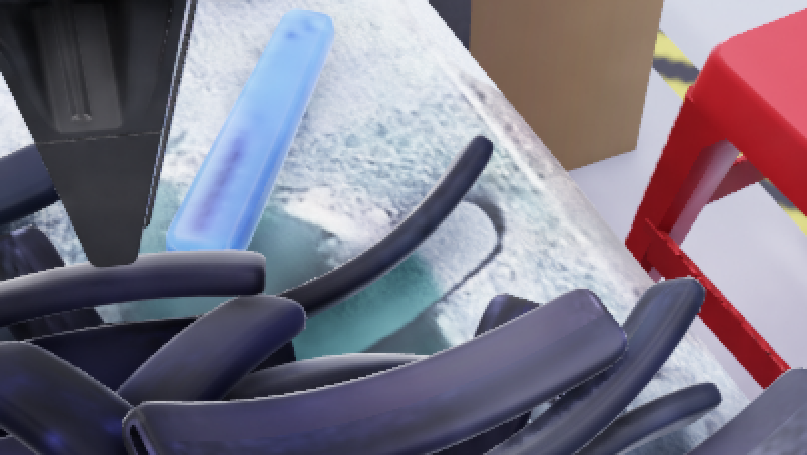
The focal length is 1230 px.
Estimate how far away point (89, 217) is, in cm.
29.1
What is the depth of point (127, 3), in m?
0.268
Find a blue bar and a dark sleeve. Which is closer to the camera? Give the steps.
Blue bar: pixel (287, 85), depth ≈ 43.0 cm
Dark sleeve: pixel (235, 267), depth ≈ 31.9 cm
Comparison: 31.9 < 43.0
Closer to the camera: dark sleeve
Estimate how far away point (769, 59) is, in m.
0.999
